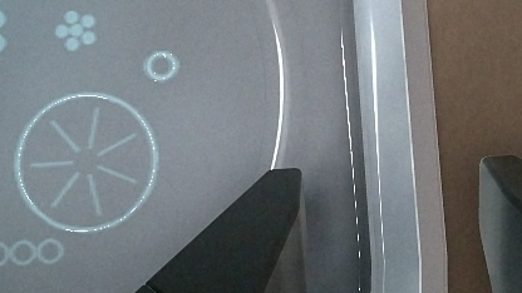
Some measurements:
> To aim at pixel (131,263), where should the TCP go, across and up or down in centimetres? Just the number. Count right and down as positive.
[-3.5, 1.4]
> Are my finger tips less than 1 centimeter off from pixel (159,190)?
No.
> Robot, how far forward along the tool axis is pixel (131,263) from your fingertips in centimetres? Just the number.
0.7
